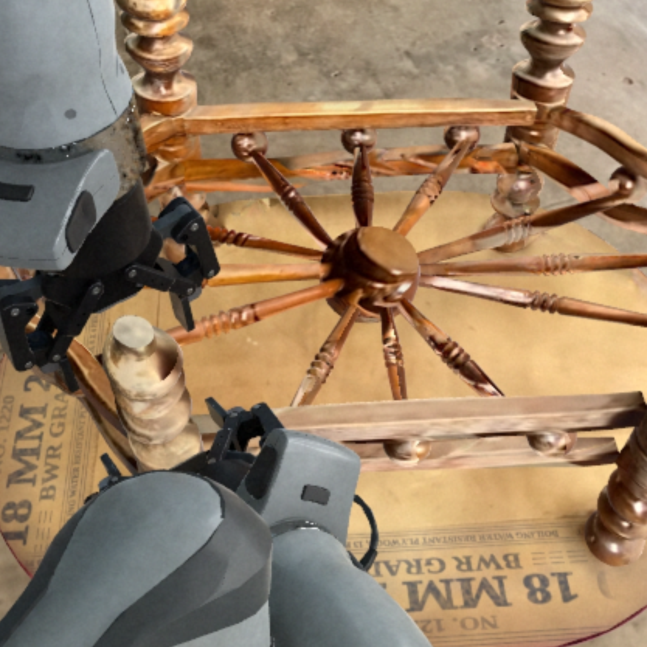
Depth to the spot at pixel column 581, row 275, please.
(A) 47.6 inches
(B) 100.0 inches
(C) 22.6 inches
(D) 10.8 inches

(A) 47.6 inches

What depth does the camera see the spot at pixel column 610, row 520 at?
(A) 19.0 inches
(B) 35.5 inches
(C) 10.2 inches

(B) 35.5 inches

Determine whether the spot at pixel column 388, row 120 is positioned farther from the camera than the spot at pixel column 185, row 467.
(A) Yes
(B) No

(A) Yes

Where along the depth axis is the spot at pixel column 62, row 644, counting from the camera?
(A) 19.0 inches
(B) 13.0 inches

(B) 13.0 inches

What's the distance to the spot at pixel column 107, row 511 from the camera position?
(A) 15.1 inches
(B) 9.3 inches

(A) 15.1 inches

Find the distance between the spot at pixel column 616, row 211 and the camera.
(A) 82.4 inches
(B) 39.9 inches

(B) 39.9 inches

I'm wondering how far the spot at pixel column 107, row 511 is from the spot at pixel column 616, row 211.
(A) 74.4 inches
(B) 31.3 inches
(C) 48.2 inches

(B) 31.3 inches

